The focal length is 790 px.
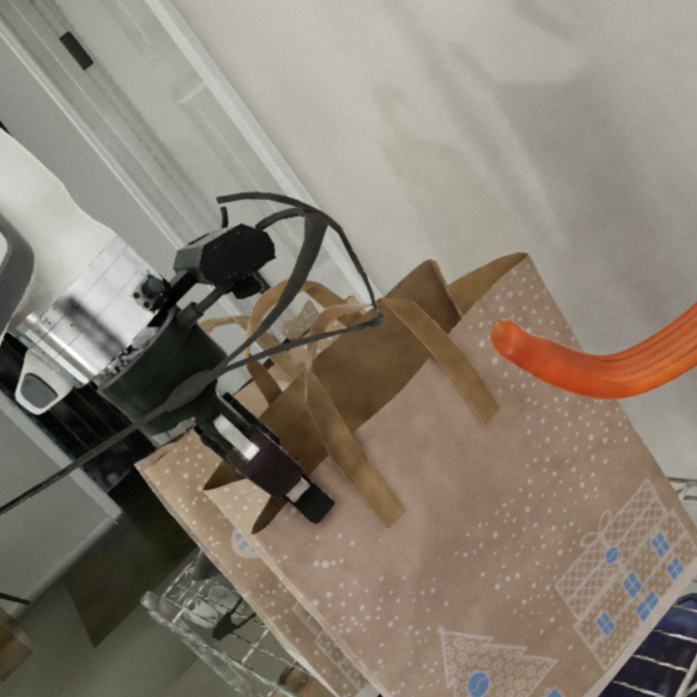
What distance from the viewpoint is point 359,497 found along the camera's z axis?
0.564 metres

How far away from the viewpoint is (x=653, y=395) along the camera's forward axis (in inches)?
41.28

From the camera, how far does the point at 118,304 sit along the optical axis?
0.453m

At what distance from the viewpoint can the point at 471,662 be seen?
24.28 inches

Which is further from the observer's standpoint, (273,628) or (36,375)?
(273,628)

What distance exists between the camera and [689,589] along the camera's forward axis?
1386 millimetres

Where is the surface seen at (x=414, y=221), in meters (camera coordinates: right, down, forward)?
(0.095, -0.183, 1.184)

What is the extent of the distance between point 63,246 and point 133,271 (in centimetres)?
4.1

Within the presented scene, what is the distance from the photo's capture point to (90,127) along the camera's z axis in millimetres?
2039

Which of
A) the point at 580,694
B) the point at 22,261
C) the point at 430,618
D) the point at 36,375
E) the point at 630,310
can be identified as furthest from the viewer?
the point at 630,310

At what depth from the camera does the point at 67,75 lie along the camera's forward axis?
2016mm

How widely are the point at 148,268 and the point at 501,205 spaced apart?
0.616 m

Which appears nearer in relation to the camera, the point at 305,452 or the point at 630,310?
the point at 305,452

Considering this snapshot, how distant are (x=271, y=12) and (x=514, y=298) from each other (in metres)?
0.649

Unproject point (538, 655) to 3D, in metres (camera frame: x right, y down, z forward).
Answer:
(0.158, 0.256, 0.647)

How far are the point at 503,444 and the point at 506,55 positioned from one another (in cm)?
42.2

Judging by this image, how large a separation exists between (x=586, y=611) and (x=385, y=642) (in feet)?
0.628

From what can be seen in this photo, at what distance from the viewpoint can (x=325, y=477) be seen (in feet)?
1.815

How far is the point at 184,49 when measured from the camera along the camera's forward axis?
1310 mm

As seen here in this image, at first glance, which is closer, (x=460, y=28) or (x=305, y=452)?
(x=305, y=452)

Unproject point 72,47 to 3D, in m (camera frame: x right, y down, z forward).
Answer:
(-0.689, -0.745, 2.012)

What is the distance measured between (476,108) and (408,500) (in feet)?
1.676

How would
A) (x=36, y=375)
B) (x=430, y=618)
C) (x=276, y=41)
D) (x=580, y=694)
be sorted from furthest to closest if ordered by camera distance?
(x=276, y=41) > (x=580, y=694) > (x=430, y=618) > (x=36, y=375)
